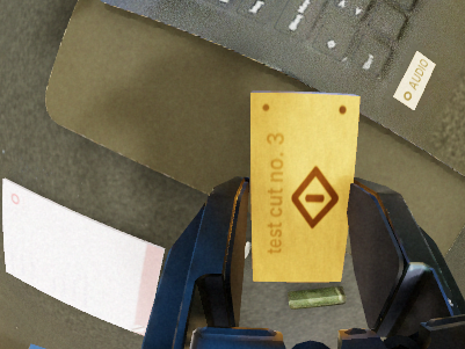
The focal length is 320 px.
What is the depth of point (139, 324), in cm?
20.8
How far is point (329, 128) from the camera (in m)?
0.095
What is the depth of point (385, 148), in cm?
15.7
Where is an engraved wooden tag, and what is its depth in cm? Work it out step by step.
Position in the image: (299, 130)
Edge pixels: (250, 186), (350, 186)
Apparent size = 350 - 250 = 100 px
True size: about 3.2 cm
Depth = focal length * true size / apparent size = 320 * 3.2 / 100 = 10.2 cm
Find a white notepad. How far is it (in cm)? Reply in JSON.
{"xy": [115, 257], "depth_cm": 19.0}
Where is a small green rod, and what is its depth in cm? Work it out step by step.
Position in the image: (302, 298)
Edge pixels: (288, 300), (345, 294)
Apparent size = sqrt((345 - 288)^2 + (300 - 294)^2) = 57 px
True size: about 3.7 cm
Depth = focal length * true size / apparent size = 320 * 3.7 / 57 = 20.8 cm
